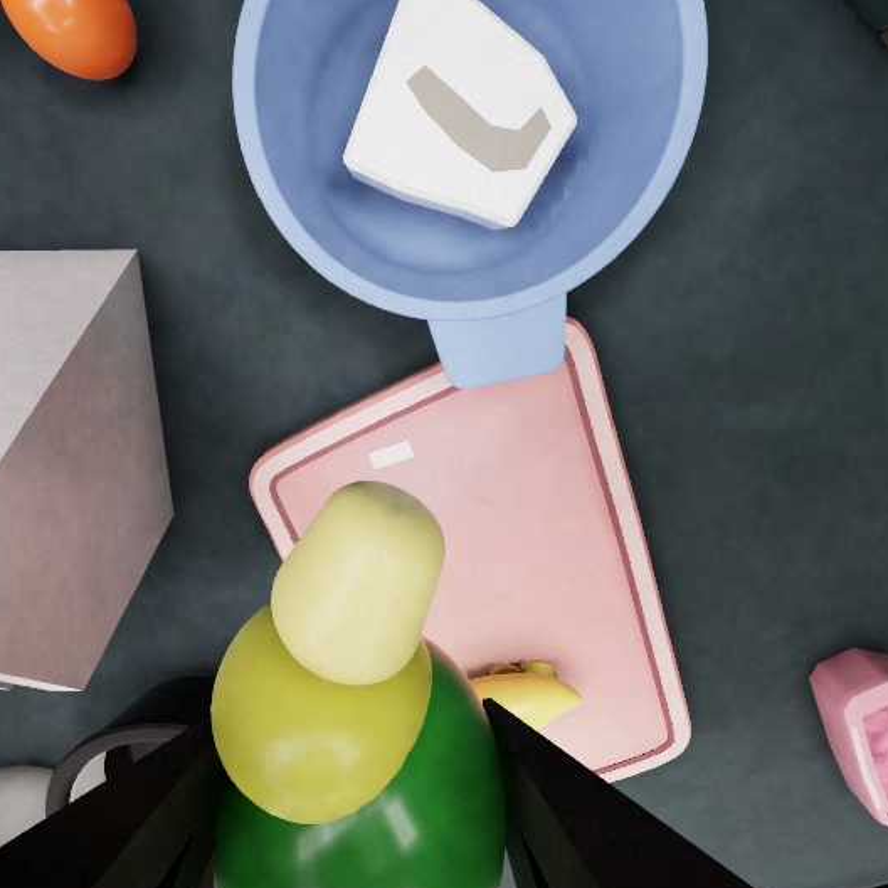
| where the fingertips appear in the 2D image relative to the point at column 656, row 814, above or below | above |
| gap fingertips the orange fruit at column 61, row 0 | 19 centimetres |
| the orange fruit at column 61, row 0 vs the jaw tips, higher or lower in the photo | higher |
